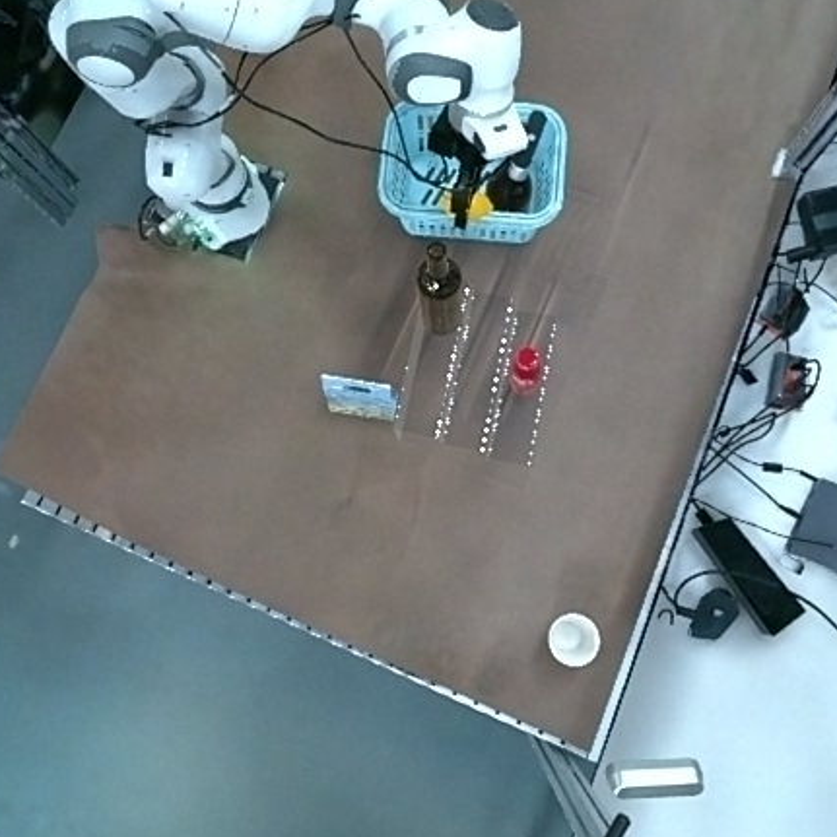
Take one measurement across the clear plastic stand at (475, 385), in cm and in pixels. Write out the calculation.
Actual size ≈ 28.3 cm
Edges: (462, 448), (494, 295)
Size in pixels = √((494 − 462)² + (448 − 295)²) = 156 px
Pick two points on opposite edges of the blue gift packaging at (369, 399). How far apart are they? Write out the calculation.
Actual size ≈ 12.9 cm
Edges: (324, 392), (396, 404)
Size in pixels = √((396 − 324)² + (404 − 392)²) = 73 px
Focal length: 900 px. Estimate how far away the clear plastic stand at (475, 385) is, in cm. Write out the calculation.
Depth = focal length × actual size ÷ size in pixels = 900 × 28.3 ÷ 156 = 163.3 cm
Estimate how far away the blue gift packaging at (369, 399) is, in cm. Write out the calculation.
Depth = focal length × actual size ÷ size in pixels = 900 × 12.9 ÷ 73 = 159.0 cm
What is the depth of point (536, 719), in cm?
154.7
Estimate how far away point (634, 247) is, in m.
1.734
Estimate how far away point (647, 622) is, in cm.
157.4
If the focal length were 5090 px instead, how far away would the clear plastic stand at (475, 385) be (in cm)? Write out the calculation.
Depth = focal length × actual size ÷ size in pixels = 5090 × 28.3 ÷ 156 = 923.4 cm
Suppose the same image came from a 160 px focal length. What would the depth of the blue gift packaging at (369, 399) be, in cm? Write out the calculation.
Depth = focal length × actual size ÷ size in pixels = 160 × 12.9 ÷ 73 = 28.3 cm
